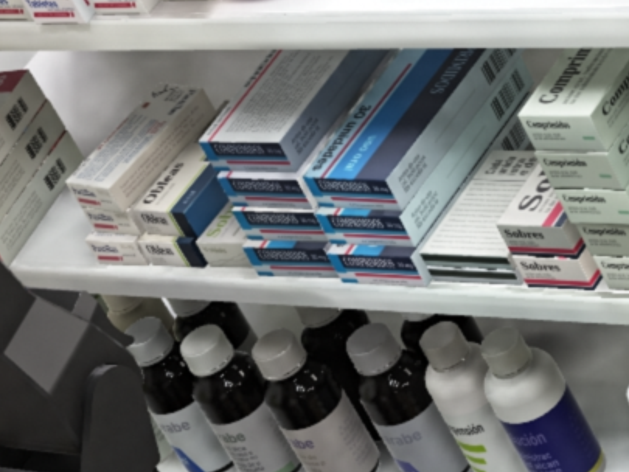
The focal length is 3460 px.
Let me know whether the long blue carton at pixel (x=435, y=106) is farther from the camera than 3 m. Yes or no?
No.
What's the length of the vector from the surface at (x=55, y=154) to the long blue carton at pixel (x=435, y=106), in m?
Roughly 0.36 m.
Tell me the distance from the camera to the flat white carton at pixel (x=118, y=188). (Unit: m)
Roughly 2.17 m.
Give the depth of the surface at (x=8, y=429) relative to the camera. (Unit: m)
Roughly 1.70 m.
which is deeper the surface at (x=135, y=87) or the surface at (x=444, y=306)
The surface at (x=135, y=87).
